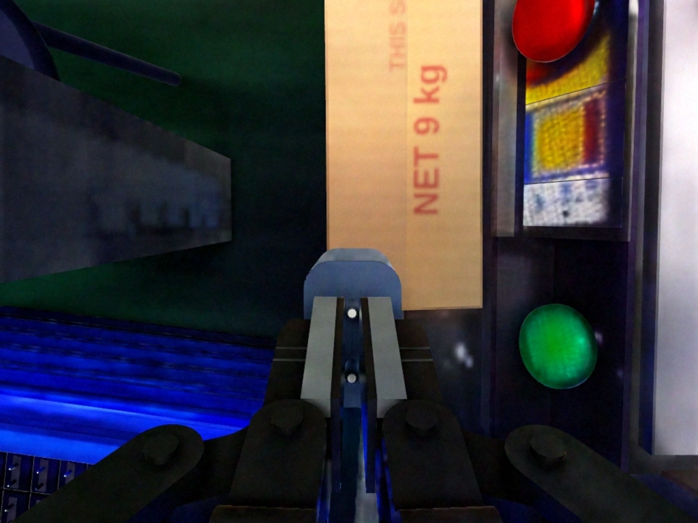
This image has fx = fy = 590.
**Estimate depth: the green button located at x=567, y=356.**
0.262 m

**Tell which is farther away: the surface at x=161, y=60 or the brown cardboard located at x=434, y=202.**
The surface at x=161, y=60

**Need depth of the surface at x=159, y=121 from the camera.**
1.018 m

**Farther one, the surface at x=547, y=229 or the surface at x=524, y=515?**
The surface at x=547, y=229

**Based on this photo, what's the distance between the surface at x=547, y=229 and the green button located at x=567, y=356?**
0.059 m

